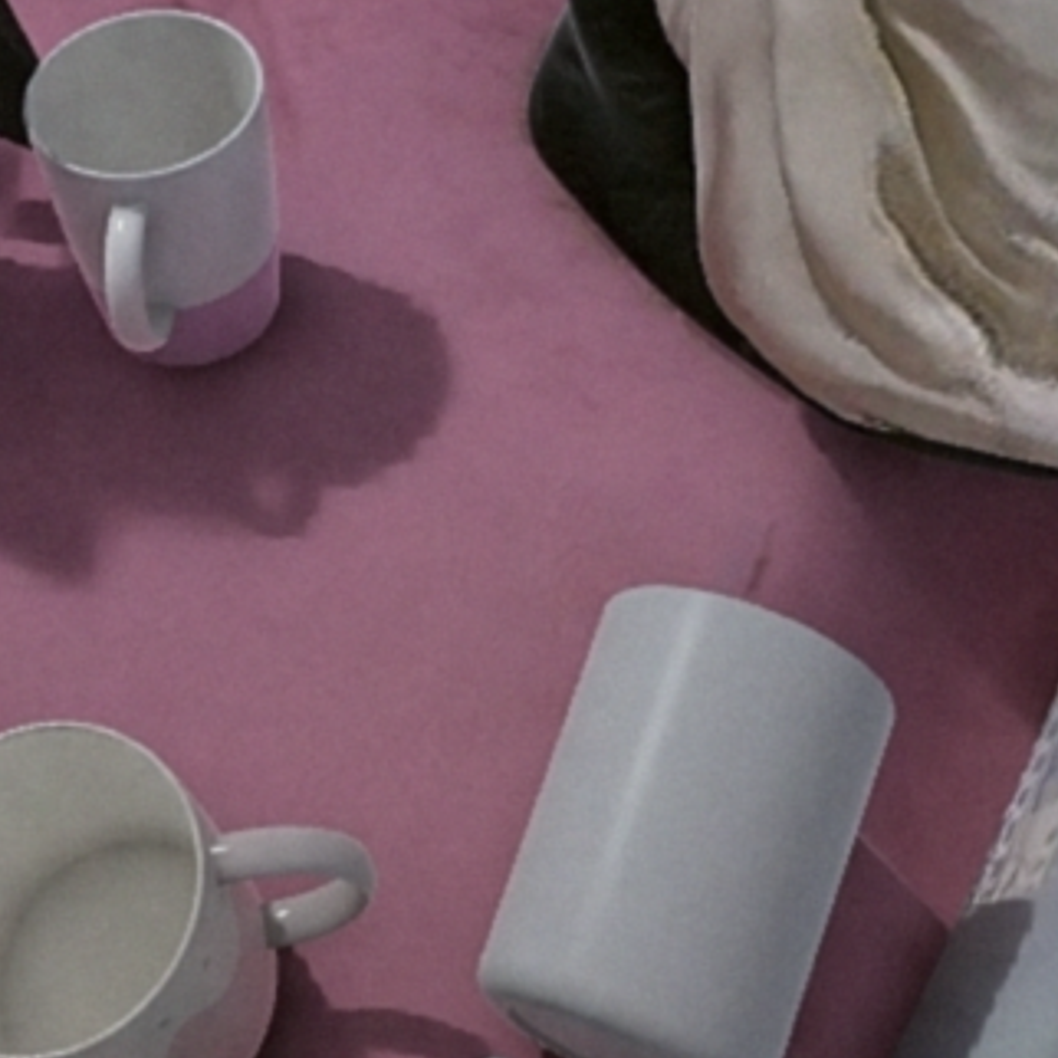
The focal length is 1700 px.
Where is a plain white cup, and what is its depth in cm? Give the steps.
Pixel: (717, 777)
Edges: (539, 794), (834, 898)
Span in pixels = √((834 - 539)² + (898 - 794)²) = 313 px
Actual span ≈ 7.7 cm
Distance from the camera = focal length × actual span / span in pixels = 1700 × 7.7 / 313 = 41.8 cm
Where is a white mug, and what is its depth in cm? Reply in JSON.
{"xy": [11, 895], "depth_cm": 49.1}
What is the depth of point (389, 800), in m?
0.511
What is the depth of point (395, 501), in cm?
58.1
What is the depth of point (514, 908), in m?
0.428
